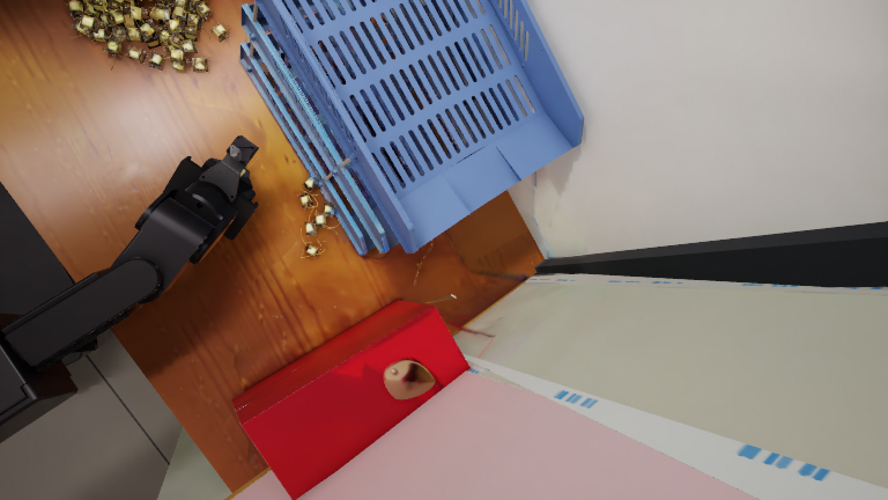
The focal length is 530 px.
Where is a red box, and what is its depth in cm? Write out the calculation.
Pixel: (300, 433)
Edge pixels: (259, 452), (446, 327)
Apparent size = sqrt((446 - 259)^2 + (452 - 327)^2) = 225 px
Physical size ≈ 26.9 cm
Distance from the camera = focal length * physical size / apparent size = 530 * 26.9 / 225 = 63.4 cm
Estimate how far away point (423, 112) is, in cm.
61.4
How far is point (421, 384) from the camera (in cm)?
68.5
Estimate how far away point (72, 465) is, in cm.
130.4
